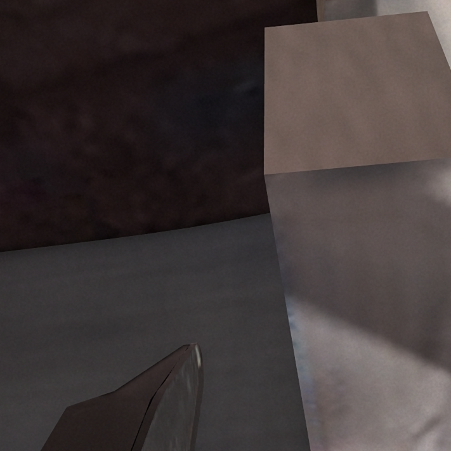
Operator: Do you know how far the fingertips are from the spot at [252, 410] (inches)?
Robot: Roughly 1.5 inches.
Operator: Do you know how far the fingertips are from the spot at [247, 359] (inches)?
Robot: Roughly 1.7 inches.
Operator: Do you know how far the fingertips are from the spot at [150, 254] (inches)?
Robot: Roughly 3.4 inches.
